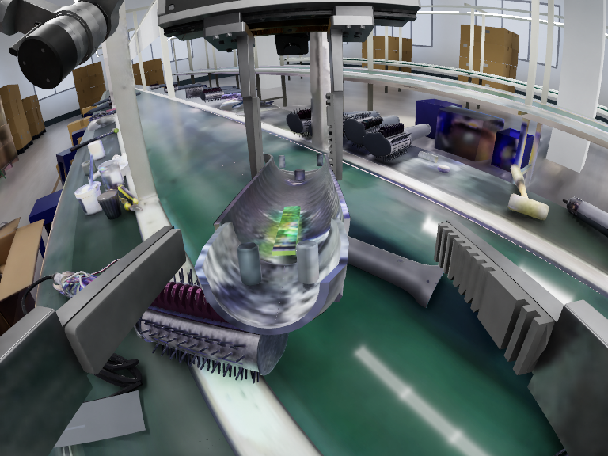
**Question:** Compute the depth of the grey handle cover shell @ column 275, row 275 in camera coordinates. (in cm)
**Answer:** 9.5 centimetres.

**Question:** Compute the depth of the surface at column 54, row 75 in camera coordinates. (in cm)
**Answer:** 19.9 centimetres.

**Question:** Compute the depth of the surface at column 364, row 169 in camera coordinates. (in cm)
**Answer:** 67.5 centimetres.

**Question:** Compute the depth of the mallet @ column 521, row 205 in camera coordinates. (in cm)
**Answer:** 47.3 centimetres.

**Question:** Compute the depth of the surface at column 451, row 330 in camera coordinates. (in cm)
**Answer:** 29.8 centimetres.

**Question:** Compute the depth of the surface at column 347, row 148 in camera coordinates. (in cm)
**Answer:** 80.2 centimetres.

